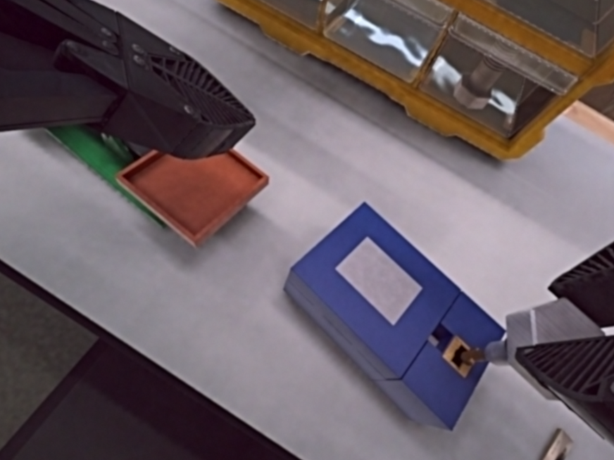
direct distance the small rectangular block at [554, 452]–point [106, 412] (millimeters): 572
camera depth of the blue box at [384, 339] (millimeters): 183
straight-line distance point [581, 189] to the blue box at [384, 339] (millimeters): 345
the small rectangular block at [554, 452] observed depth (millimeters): 215
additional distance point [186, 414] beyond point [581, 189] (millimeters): 162
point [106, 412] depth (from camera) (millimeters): 496
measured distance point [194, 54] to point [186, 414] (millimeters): 514
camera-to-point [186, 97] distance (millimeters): 141
